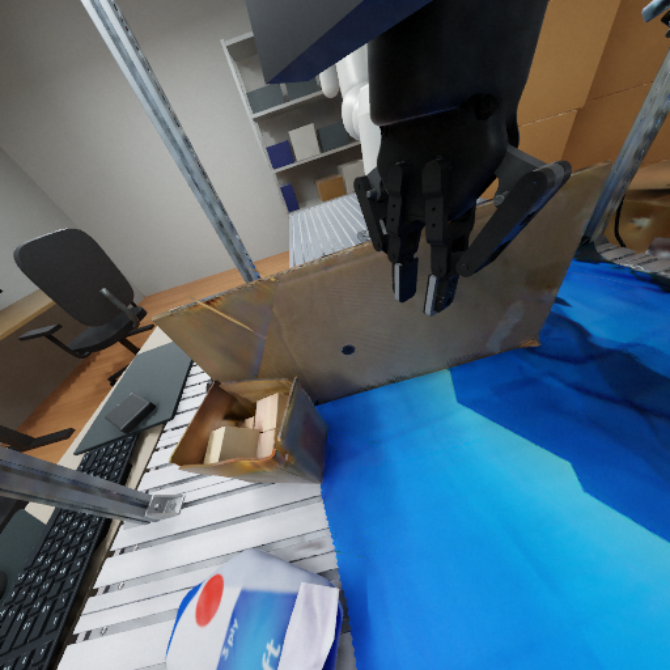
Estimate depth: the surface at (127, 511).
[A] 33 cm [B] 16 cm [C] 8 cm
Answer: [A] 33 cm
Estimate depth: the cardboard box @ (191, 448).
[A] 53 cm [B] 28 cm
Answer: [B] 28 cm
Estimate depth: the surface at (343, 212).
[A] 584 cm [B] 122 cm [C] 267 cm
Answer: [B] 122 cm
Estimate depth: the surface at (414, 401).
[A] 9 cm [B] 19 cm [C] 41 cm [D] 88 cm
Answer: [C] 41 cm
